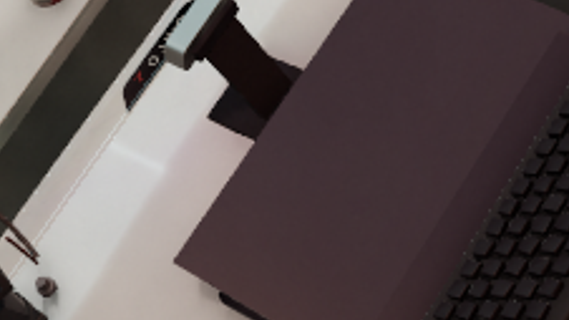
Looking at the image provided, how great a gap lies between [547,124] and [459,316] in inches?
7.09

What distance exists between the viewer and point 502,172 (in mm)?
1019

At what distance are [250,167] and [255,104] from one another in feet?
0.262

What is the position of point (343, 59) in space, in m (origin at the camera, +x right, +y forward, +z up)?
(0.051, 1.087, 0.087)

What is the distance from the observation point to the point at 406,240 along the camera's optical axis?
3.311 feet

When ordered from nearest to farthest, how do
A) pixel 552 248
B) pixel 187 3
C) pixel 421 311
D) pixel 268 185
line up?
pixel 552 248 < pixel 421 311 < pixel 268 185 < pixel 187 3

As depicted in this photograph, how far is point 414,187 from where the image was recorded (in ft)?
3.371

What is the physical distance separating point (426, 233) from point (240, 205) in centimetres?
15.5

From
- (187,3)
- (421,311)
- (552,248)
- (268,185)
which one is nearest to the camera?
(552,248)

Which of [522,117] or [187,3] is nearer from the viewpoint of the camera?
[522,117]

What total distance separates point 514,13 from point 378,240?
235mm

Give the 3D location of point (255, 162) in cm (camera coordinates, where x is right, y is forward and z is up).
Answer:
(-2.5, 105.7, -0.2)

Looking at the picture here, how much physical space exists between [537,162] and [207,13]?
303mm

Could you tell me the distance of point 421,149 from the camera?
1.041 m

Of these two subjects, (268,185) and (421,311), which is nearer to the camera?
(421,311)

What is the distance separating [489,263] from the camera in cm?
92.8

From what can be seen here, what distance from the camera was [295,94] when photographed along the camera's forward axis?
1.079 meters

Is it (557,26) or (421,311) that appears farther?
(557,26)

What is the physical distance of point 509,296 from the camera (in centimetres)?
90.2

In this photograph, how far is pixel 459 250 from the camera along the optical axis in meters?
0.995

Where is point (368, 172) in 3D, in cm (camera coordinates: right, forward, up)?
(6.9, 103.9, -1.0)

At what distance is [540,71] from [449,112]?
8.2 cm

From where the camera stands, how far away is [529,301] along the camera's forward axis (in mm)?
890
